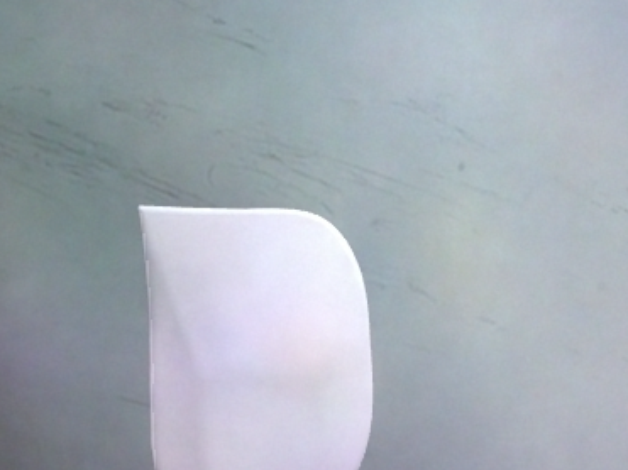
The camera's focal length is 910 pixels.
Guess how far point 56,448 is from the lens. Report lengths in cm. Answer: about 79 centimeters
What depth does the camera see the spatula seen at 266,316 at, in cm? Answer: about 16 centimeters
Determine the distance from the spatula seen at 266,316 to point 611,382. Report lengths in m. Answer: about 0.76 meters
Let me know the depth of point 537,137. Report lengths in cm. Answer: about 75 centimeters
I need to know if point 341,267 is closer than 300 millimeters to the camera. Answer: yes
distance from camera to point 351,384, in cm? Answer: about 16 centimeters
